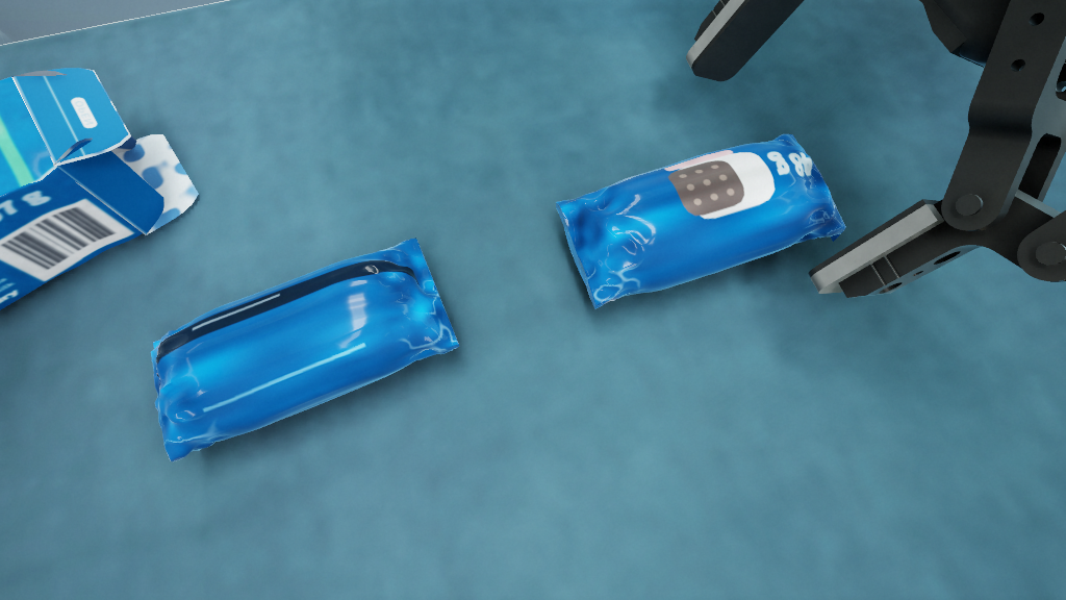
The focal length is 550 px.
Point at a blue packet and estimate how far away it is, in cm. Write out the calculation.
Pixel: (686, 229)
Edge pixels: (571, 253), (824, 181)
Span in the image = √((824 − 571)² + (253 − 181)²) = 263 px
Actual span ≈ 9.3 cm
Distance from the camera = focal length × actual span ÷ span in the image = 550 × 9.3 ÷ 263 = 19.4 cm
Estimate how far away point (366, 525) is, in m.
0.19
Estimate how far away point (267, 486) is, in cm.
19.3
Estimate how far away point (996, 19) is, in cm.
12.6
